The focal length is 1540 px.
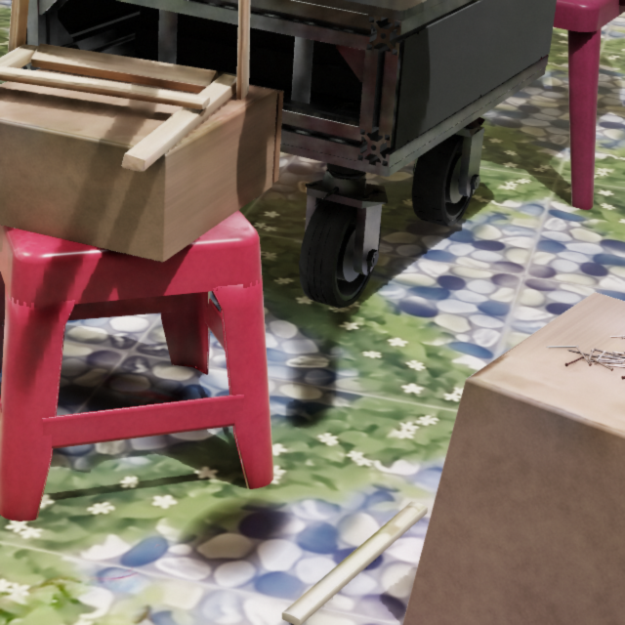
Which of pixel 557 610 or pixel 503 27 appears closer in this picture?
pixel 557 610

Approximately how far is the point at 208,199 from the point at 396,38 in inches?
14.02

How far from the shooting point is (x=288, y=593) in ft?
4.514

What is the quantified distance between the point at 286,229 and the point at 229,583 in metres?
0.854

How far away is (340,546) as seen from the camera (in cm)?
144.9

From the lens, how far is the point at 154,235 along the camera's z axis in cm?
136.0

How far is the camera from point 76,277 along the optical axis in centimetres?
138.7

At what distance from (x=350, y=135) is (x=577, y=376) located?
55.2 centimetres

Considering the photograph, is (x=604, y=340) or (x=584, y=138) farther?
(x=584, y=138)

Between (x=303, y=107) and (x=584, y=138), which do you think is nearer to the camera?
(x=303, y=107)

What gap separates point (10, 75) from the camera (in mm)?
1427

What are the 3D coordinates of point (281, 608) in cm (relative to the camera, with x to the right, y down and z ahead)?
(-2.7, 26.0, 135.4)

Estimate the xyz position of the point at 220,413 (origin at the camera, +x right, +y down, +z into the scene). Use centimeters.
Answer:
(-8.9, 9.7, 148.7)

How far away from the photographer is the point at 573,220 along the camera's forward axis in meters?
2.259

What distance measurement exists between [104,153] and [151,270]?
4.83 inches

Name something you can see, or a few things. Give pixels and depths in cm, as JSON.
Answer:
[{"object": "thin tan stick", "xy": [309, 603], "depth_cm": 134.8}, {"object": "red plastic chair", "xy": [584, 105], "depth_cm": 225.3}, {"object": "red plastic stool", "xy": [65, 292], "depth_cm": 138.8}]

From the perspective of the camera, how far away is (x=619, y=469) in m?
1.172

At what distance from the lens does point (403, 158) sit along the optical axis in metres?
1.733
